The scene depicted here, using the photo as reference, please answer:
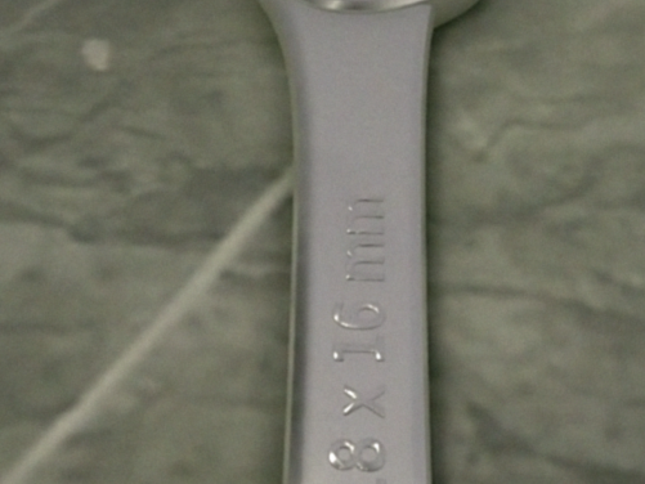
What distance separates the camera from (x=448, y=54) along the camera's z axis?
0.581ft

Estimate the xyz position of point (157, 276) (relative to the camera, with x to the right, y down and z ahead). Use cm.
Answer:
(-1.9, 0.4, 15.1)

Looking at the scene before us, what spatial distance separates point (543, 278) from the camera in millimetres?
151

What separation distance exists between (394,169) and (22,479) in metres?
0.055

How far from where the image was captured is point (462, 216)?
158 millimetres

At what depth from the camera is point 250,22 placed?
18.1 centimetres

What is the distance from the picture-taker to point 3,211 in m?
0.157

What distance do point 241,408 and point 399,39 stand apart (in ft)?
0.184

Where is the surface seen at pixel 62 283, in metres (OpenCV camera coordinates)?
(-0.029, 0.005, 0.150)

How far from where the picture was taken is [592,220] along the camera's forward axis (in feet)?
0.517

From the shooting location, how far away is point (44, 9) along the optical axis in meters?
0.182

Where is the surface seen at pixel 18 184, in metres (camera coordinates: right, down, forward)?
(-0.036, -0.007, 0.160)

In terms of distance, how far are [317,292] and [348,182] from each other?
17 millimetres

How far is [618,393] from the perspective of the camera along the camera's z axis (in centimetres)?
14.1

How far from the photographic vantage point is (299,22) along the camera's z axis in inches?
6.78
